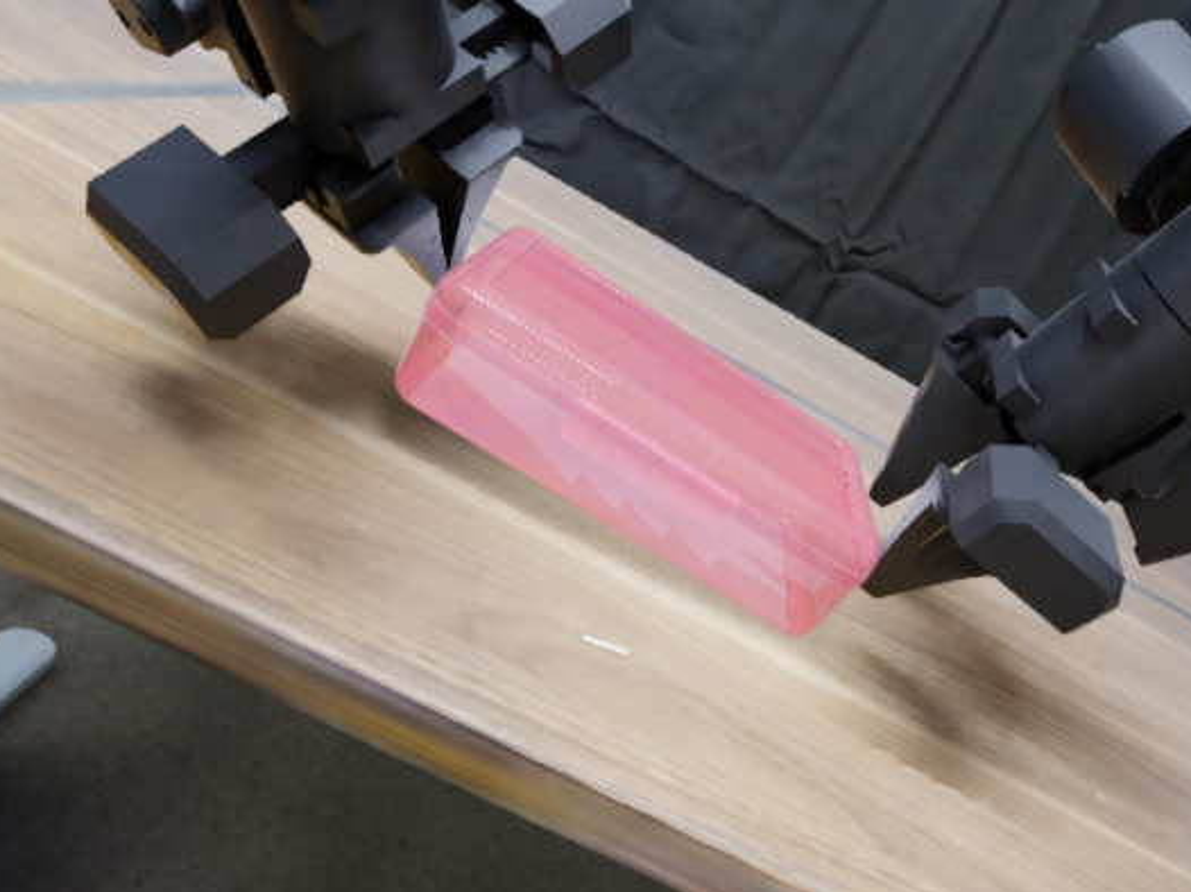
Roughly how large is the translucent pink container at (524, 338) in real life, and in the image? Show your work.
Actual span ≈ 19.8 cm
Edges: (431, 292), (876, 565)
Apparent span = sqrt((876 - 431)^2 + (565 - 292)^2) = 522 px
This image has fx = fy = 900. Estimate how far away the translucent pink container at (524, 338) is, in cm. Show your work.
Depth = focal length * actual span / apparent span = 900 * 19.8 / 522 = 34.1 cm
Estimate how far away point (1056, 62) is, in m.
0.909
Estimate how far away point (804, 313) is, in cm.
100.1
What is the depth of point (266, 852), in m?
1.139
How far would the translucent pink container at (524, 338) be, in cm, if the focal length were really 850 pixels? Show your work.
Depth = focal length * actual span / apparent span = 850 * 19.8 / 522 = 32.2 cm
